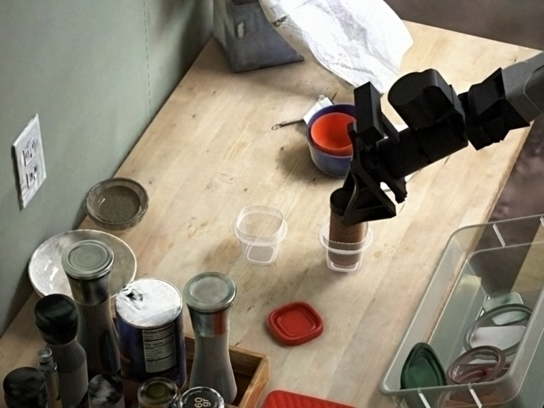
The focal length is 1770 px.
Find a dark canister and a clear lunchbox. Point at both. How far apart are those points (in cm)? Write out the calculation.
Dark canister: at (154, 357), depth ≈ 221.4 cm
Clear lunchbox: at (263, 232), depth ≈ 249.1 cm
Difference in the image plane ≈ 20.3 cm
Depth difference = 249.1 - 221.4 = 27.7 cm
Total distance = √(difference in the image plane² + depth difference²) = √(20.3² + 27.7²) = 34.3 cm
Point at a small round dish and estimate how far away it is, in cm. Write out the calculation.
Position in the image: (121, 208)
Edges: (84, 204), (148, 204)
Span in the image = 148 - 84 = 64 px
True span ≈ 9.1 cm
Depth = focal length · true span / span in the image = 1770 · 9.1 / 64 = 251.7 cm
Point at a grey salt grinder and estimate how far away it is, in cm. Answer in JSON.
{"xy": [207, 309], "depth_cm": 212.6}
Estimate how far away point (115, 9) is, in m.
2.489
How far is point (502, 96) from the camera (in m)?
2.246
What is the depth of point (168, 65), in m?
2.749
